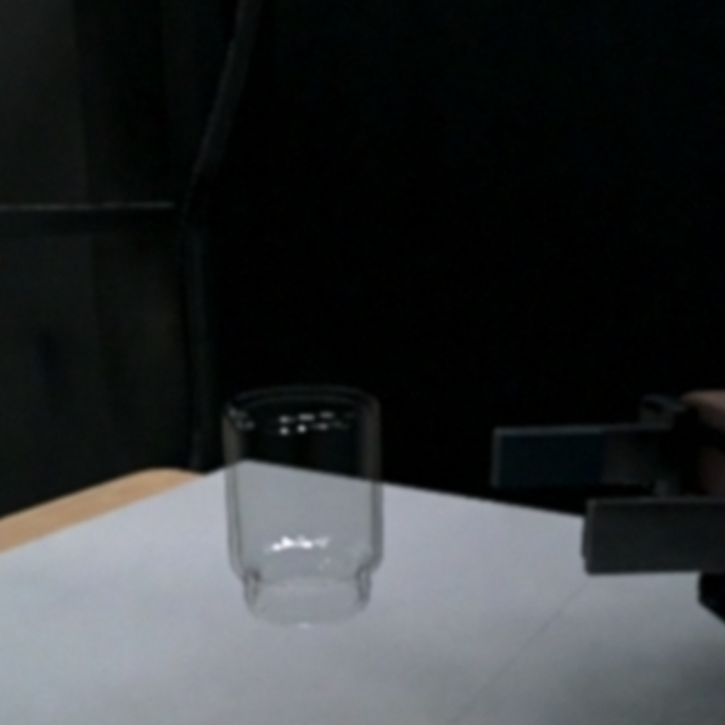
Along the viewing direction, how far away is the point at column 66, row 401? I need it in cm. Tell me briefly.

213 cm, roughly.

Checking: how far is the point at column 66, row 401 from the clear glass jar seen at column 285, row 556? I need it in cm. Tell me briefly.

Around 183 cm, point to point.

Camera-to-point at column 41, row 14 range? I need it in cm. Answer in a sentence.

It's 198 cm away.

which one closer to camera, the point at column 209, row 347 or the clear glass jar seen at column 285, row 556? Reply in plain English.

The clear glass jar seen at column 285, row 556, it seems.

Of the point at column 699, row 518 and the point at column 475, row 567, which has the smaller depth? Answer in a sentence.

It looks like the point at column 699, row 518 is nearer.

